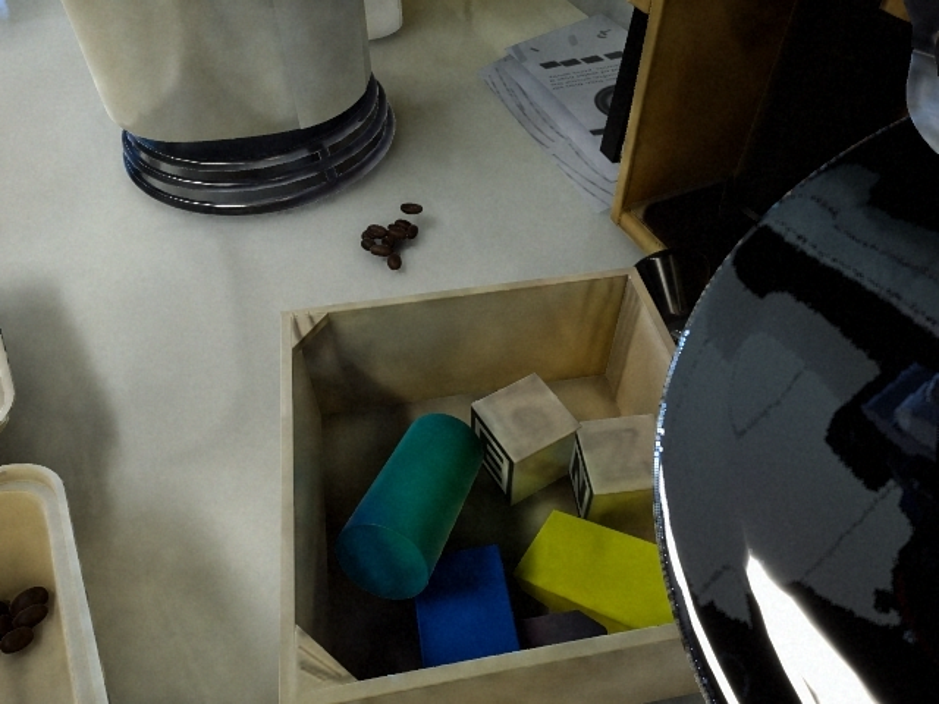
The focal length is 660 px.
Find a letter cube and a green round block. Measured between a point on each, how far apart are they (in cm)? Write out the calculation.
Letter cube: pixel (506, 420), depth ≈ 23.5 cm
Green round block: pixel (386, 549), depth ≈ 18.9 cm
Offset across the image ≈ 4.9 cm
Depth offset = 23.5 - 18.9 = 4.6 cm
Straight-line distance = √(offset across the image² + depth offset²) = √(4.9² + 4.6²) = 6.7 cm
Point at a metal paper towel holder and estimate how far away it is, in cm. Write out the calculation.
Pixel: (241, 153)
Edge pixels: (136, 185), (394, 126)
Size in the image = √((394 - 136)² + (185 - 126)²) = 265 px
True size ≈ 15.4 cm
Distance = focal length × true size / size in the image = 660 × 15.4 / 265 = 38.4 cm
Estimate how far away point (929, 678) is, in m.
0.071
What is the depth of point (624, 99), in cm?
33.6
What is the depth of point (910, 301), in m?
0.089
